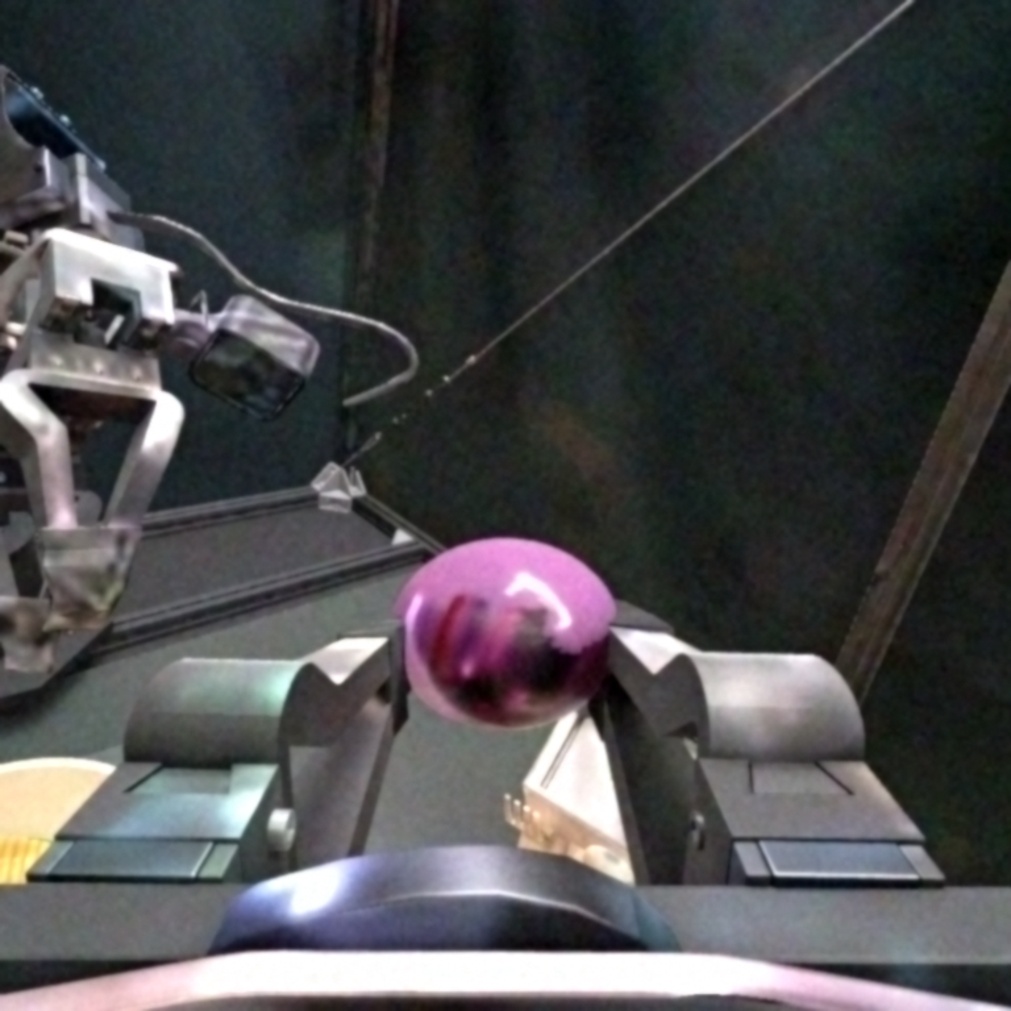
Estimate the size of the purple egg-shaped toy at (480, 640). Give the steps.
Real size ≈ 4.4 cm
Opposite edges: (405, 663), (613, 602)
Apparent size = √((613 − 405)² + (663 − 602)²) = 217 px
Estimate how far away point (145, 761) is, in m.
0.08
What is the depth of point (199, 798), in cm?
7.4
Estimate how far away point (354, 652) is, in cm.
11.9
